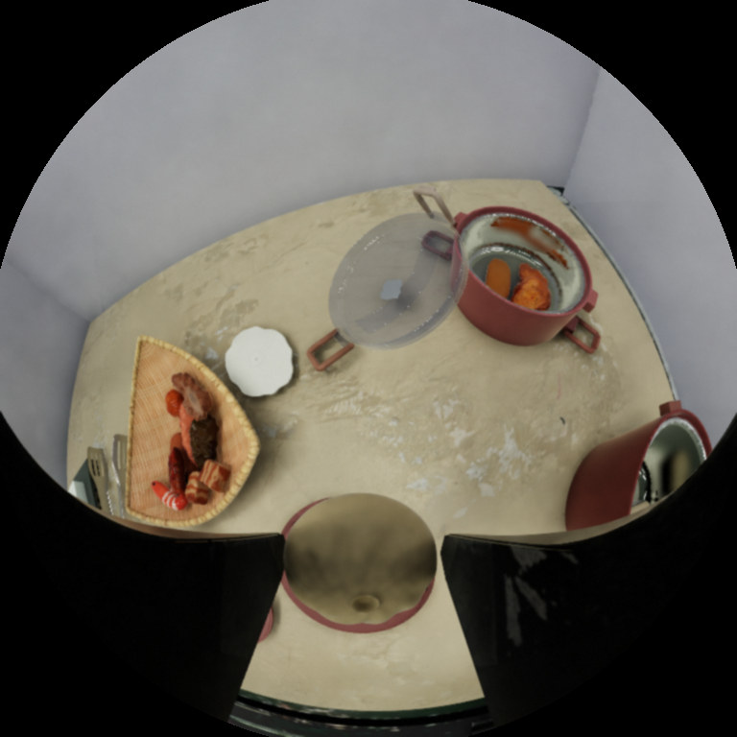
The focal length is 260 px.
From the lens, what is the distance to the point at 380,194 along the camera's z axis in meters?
0.345

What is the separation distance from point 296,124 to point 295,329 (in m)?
0.279

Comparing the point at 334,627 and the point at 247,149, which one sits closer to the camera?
the point at 334,627

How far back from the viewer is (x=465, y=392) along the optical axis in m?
0.224

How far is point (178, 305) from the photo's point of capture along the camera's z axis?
33.5cm

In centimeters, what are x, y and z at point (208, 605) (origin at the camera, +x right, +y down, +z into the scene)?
(-3.4, 5.0, 3.2)

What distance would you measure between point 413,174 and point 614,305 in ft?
1.142

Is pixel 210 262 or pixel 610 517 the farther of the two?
pixel 210 262

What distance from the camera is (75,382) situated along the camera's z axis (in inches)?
13.90

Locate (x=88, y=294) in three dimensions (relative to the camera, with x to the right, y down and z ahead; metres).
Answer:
(-0.652, -0.173, 0.342)

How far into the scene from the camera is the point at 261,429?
0.242 meters

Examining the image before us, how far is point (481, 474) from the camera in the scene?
197mm

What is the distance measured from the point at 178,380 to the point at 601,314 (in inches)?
19.22

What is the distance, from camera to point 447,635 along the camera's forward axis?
14.3 centimetres

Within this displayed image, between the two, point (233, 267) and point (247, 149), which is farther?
point (233, 267)

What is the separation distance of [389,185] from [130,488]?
0.561 meters

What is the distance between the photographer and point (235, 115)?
0.189 metres
